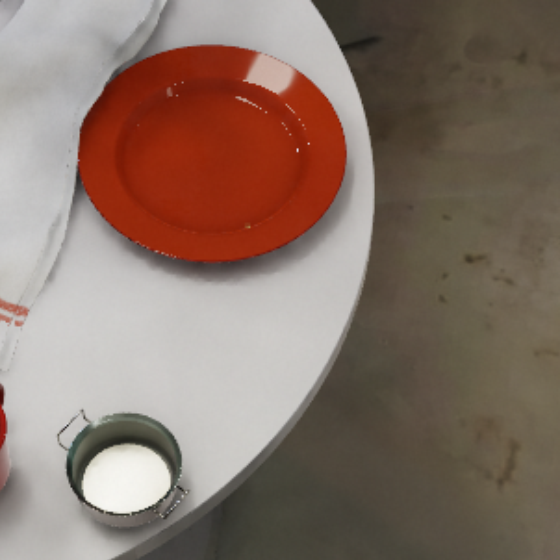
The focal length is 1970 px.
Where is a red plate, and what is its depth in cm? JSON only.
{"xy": [147, 158], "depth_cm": 190.1}
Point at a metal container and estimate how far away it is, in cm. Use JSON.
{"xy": [134, 466], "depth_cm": 174.1}
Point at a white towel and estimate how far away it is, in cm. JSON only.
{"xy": [25, 130], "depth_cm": 190.4}
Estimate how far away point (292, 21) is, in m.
1.996
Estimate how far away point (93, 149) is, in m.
1.884
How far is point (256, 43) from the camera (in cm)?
198.1
